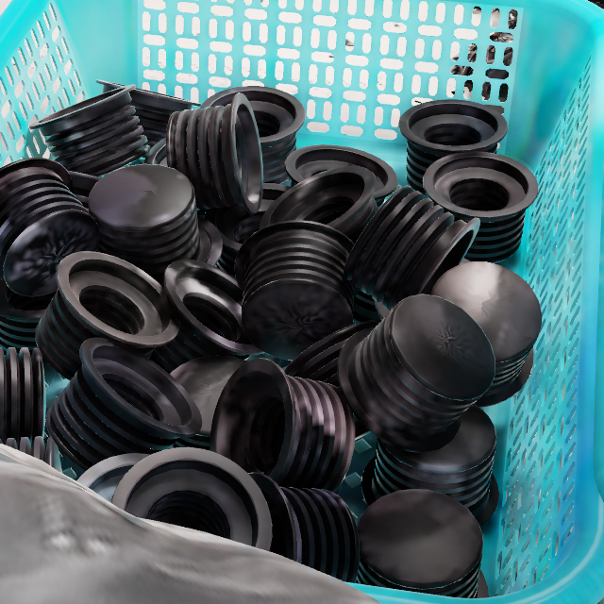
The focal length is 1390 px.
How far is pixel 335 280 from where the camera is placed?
38.7 cm

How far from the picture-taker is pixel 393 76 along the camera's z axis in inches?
19.94

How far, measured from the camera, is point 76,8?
1.656 feet

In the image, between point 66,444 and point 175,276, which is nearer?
point 66,444

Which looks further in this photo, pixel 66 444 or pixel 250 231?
pixel 250 231

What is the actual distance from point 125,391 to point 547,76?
0.206 meters

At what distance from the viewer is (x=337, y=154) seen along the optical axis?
1.565 ft

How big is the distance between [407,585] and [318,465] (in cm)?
3.9

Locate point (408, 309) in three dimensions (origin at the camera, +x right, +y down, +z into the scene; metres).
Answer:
(0.027, 0.002, 0.354)

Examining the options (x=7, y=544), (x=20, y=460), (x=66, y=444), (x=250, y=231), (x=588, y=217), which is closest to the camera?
(x=7, y=544)

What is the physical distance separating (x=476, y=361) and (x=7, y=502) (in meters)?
0.198

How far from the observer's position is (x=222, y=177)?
429 mm

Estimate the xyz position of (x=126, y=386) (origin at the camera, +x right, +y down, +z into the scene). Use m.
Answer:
(-0.048, 0.023, 0.378)

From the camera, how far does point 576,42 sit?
0.478 meters

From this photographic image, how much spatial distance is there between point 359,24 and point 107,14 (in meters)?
0.130

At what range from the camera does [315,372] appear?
14.79 inches

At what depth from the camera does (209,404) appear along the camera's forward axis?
37.9cm
